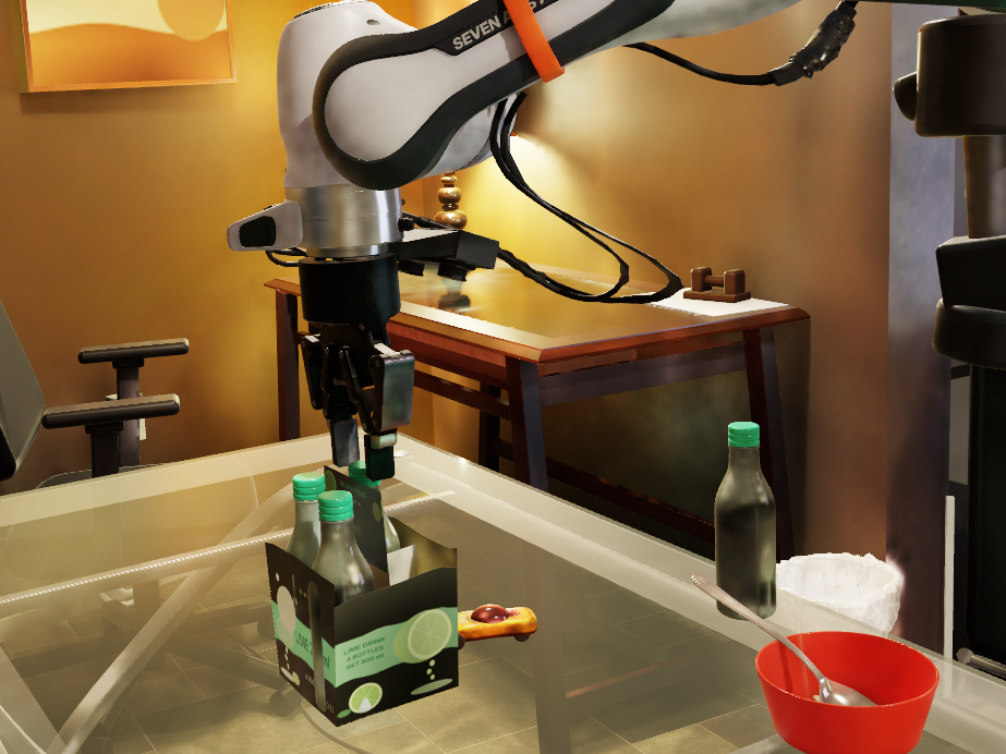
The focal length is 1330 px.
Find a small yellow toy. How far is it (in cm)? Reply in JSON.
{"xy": [476, 625], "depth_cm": 109.1}
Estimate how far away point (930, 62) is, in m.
0.382
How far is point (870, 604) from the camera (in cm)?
224.1
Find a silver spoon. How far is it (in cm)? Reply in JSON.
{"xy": [840, 693], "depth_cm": 93.6}
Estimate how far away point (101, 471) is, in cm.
237.4
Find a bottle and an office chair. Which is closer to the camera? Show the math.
Bottle: at (738, 488), depth ~ 110.0 cm
Office chair: at (16, 408), depth ~ 259.4 cm
Comparison: 110.0 < 259.4
Closer: bottle
